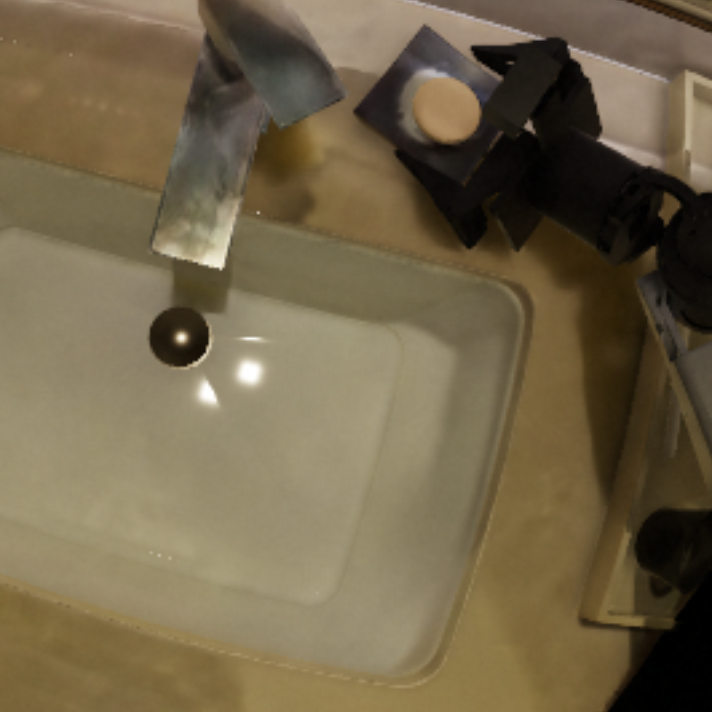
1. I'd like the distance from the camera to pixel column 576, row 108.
Approximately 16.8 inches
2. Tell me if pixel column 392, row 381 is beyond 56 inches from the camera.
Nope
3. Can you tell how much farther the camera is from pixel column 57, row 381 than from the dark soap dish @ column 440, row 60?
Approximately 3.9 inches
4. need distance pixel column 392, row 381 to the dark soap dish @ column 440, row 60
Approximately 10.7 inches
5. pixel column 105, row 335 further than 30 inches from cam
Nope
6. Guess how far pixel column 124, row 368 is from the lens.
Approximately 24.0 inches
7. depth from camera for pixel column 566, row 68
Approximately 17.6 inches
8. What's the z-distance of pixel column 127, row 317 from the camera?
Approximately 24.1 inches
